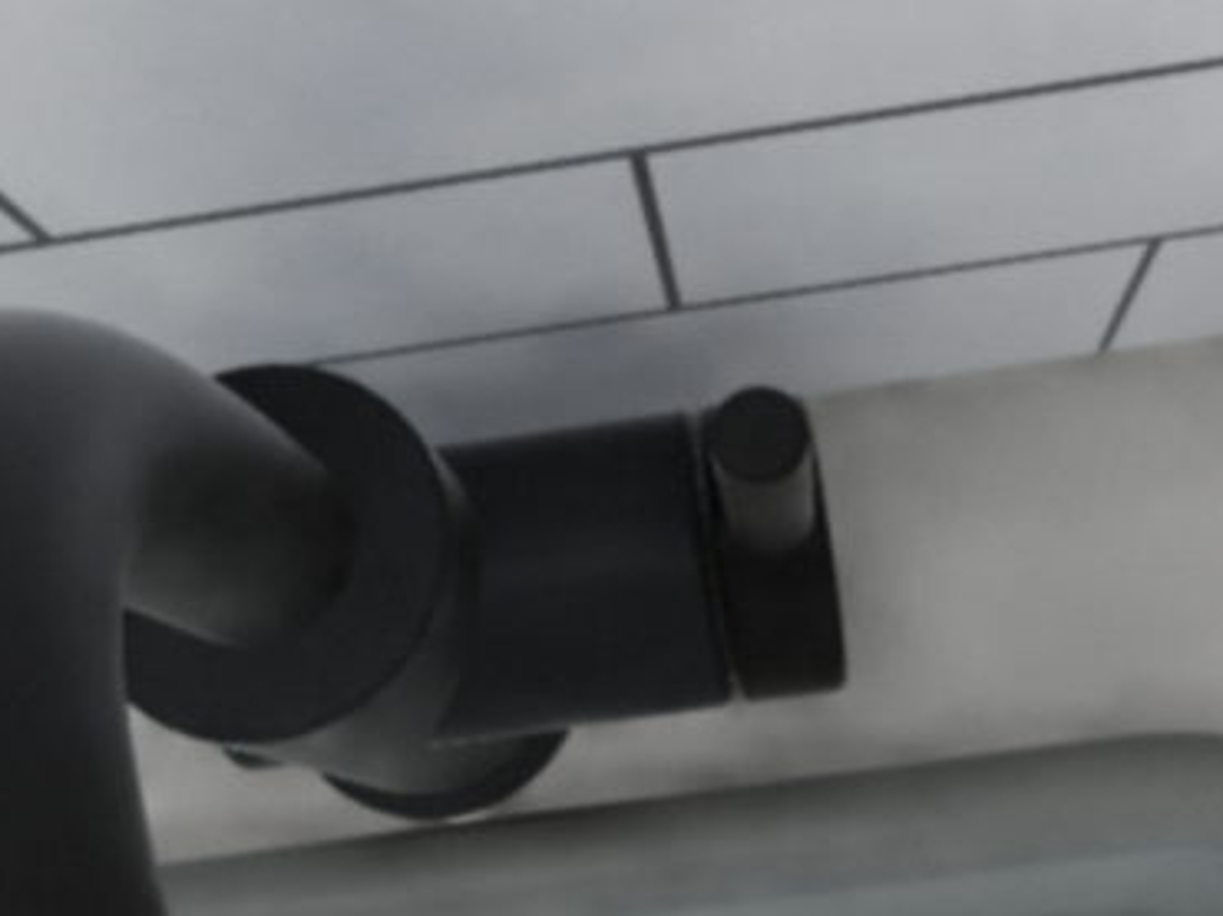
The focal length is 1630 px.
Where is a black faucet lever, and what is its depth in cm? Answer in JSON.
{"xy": [775, 603], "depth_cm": 14.4}
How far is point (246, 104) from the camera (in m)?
0.119
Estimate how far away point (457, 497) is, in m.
0.141
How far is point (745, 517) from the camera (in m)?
0.132
